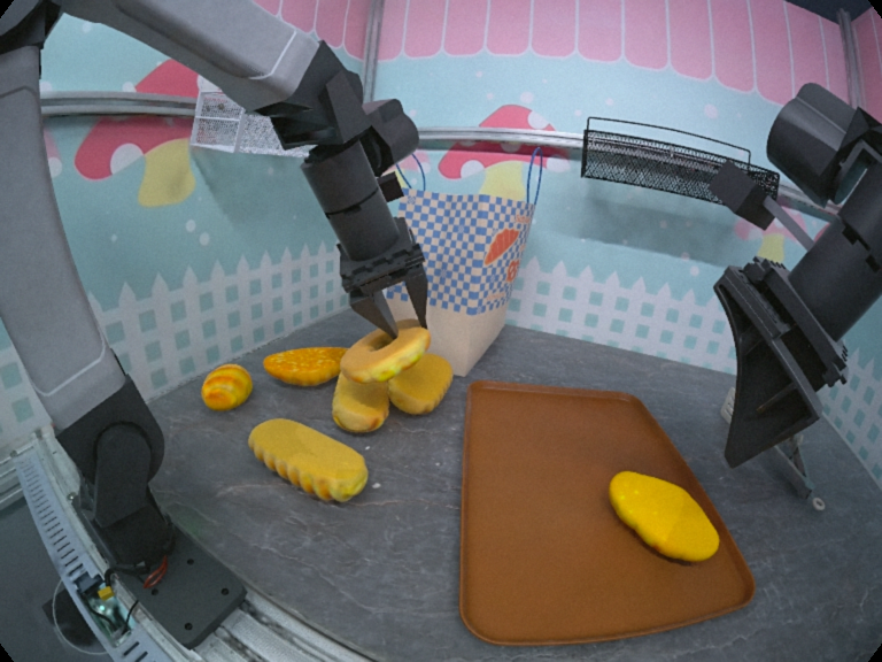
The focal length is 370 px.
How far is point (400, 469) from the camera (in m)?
0.361
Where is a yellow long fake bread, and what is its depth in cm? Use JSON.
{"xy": [665, 509], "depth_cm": 26.0}
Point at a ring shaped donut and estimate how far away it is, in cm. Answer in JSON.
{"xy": [372, 354], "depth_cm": 36.5}
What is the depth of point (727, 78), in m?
0.498
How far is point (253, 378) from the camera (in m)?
0.494
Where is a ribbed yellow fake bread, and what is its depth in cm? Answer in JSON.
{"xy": [281, 437], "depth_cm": 32.7}
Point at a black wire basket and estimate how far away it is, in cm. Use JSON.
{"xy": [586, 130], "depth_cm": 51.3}
